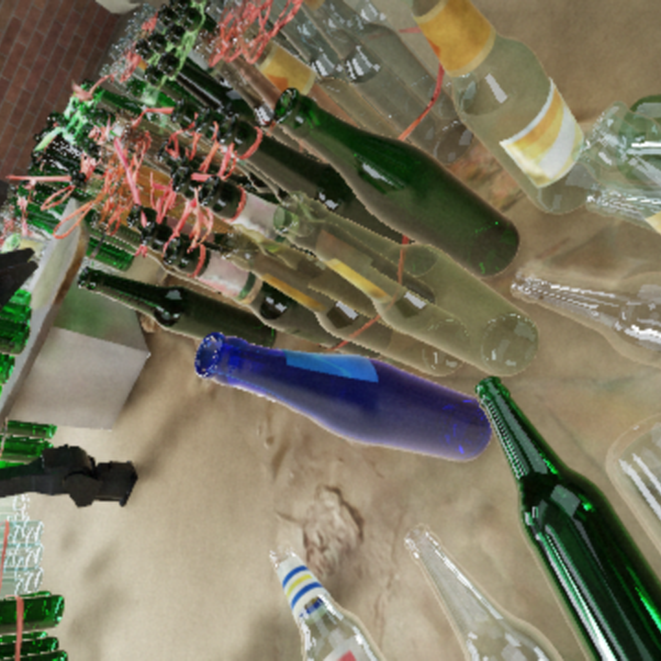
What's the actual width across the blue bottle at pixel <410, 412>?
Answer:
2.2 inches
